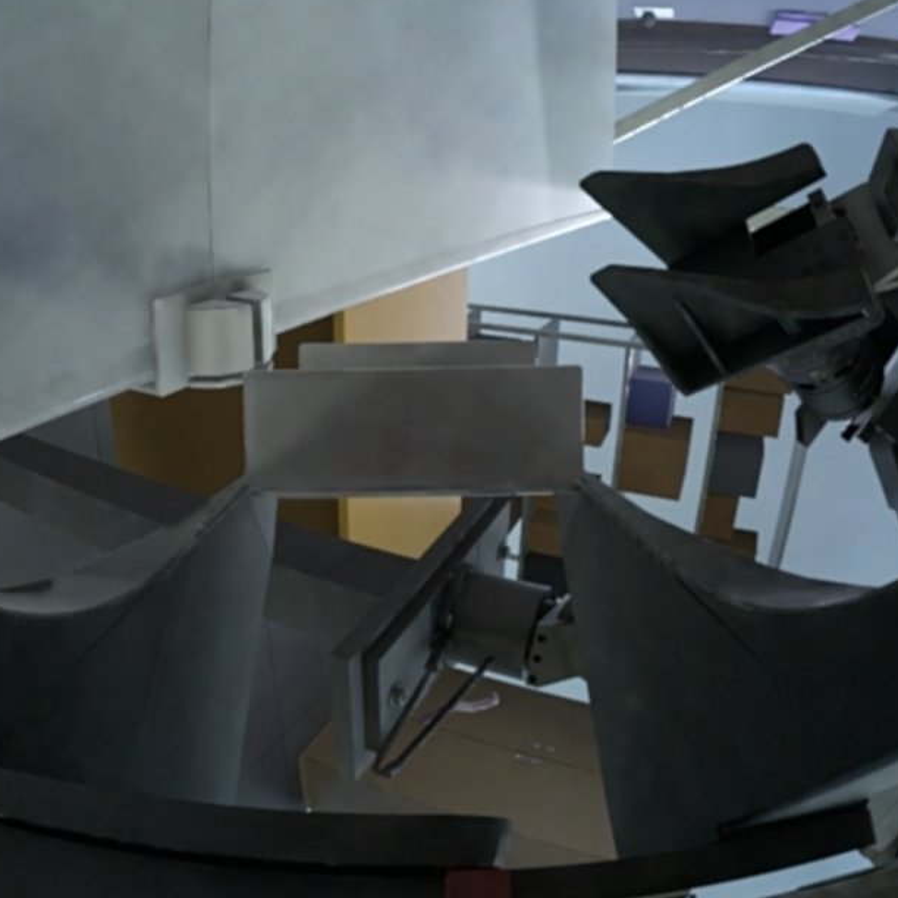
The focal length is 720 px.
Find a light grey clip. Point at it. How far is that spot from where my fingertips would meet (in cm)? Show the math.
Where the fingertips would meet: at (413, 461), depth: about 14.4 cm
Light grey clip: at (374, 437), depth: about 12.6 cm
Forward = object depth - fingertip depth = 12.6 - 14.4 = -1.8 cm
Right of the fingertips: about -0.6 cm
Down from the fingertips: about -0.7 cm
Straight-line distance = sqrt(forward^2 + right^2 + down^2) = sqrt((-1.8)^2 + (-0.6)^2 + (-0.7)^2) = 2.0 cm
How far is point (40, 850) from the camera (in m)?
0.025
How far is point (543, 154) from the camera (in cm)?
55.8
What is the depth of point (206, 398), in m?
1.607
